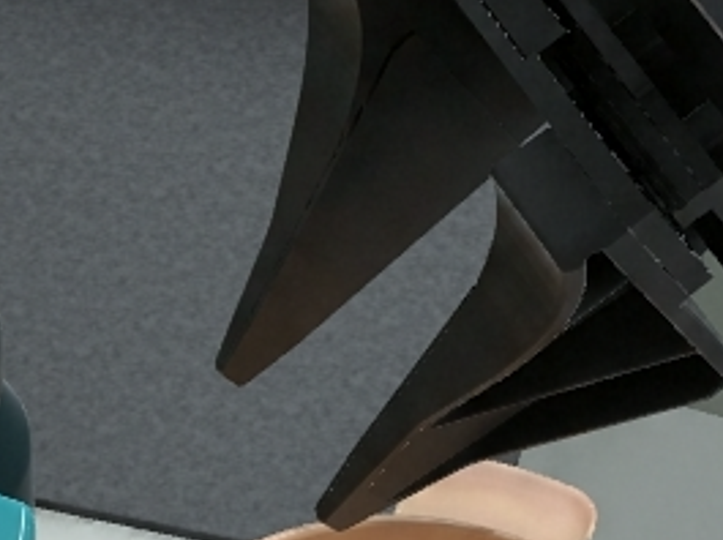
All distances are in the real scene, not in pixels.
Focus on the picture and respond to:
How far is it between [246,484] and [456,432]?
1032 mm

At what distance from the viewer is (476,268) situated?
1.75 m

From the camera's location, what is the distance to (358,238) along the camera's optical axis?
0.65 m

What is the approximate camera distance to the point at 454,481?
71.3cm

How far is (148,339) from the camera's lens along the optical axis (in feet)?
5.65

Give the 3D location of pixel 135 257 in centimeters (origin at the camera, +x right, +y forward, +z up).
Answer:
(-11.2, 175.4, 0.6)

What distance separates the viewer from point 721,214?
58.5cm

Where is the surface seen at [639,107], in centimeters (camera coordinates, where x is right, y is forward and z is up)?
(4.4, 56.1, 2.5)

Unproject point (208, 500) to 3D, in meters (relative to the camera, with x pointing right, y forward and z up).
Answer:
(-0.071, 1.662, -0.108)

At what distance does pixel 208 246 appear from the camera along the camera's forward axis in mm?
1760

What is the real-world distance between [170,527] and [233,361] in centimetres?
100.1

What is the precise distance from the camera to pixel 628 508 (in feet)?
5.50

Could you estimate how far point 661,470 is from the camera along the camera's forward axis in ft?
5.55

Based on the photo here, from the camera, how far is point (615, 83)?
0.56 metres
